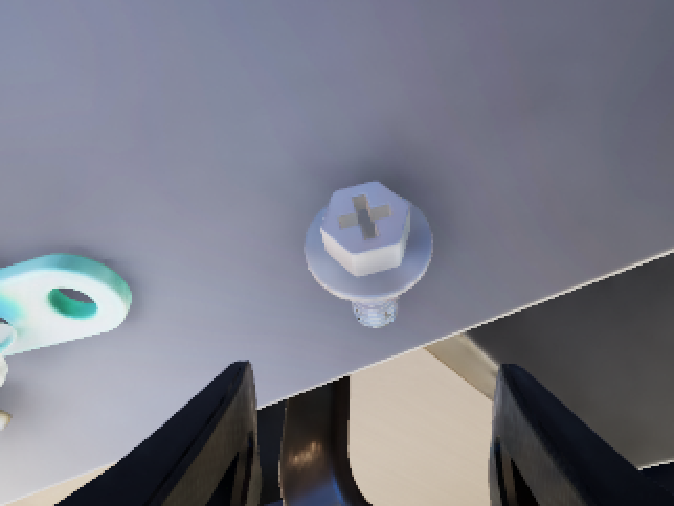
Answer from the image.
far object the teal strip @ x=42, y=306 vs the grey plastic bolt @ x=373, y=243 - The teal strip.
distance the teal strip @ x=42, y=306 to the grey plastic bolt @ x=373, y=243 - 12 centimeters.
Euclidean the spot at pixel x=413, y=373–the spot at pixel x=88, y=283 - 139 centimeters.
distance camera to the spot at pixel x=413, y=373 - 149 centimeters.
